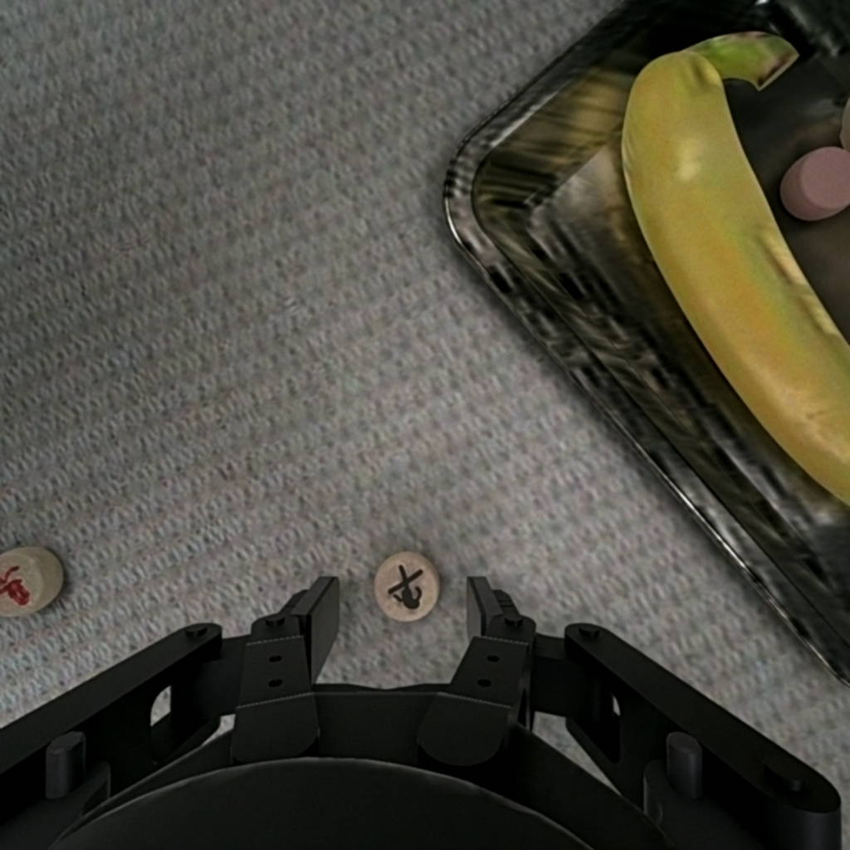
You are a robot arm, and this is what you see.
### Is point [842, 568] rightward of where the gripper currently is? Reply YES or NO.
YES

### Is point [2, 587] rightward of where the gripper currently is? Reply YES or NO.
NO

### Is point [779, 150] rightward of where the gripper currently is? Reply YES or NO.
YES

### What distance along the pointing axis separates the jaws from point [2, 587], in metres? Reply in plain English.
The axial distance from the jaws to point [2, 587] is 0.005 metres.

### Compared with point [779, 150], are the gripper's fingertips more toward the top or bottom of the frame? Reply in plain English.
The gripper's fingertips are closer to the bottom edge than point [779, 150].

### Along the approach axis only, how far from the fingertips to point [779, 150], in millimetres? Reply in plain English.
Projected onto the approach axis, the distance from the fingertips to point [779, 150] comes to 13 millimetres.

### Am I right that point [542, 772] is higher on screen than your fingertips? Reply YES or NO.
NO.

